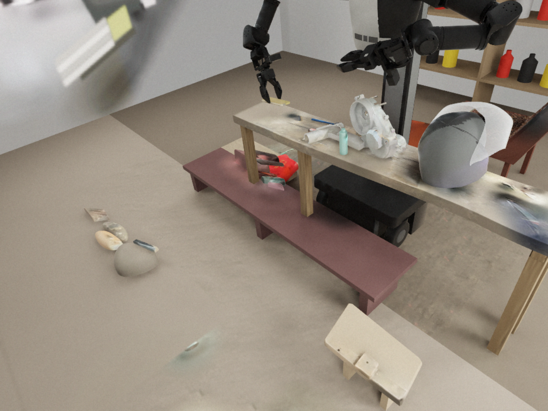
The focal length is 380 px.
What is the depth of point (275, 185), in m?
2.373
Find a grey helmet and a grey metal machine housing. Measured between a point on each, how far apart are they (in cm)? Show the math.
Grey helmet: at (459, 159), depth ≈ 136.8 cm
Grey metal machine housing: at (376, 130), depth ≈ 160.1 cm
Gap in the image plane ≈ 27.9 cm
Depth gap = 160.1 − 136.8 = 23.3 cm
Total distance = √(gap in the image plane² + depth gap²) = √(27.9² + 23.3²) = 36.3 cm
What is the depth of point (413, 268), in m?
2.046
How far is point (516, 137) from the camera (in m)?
2.123
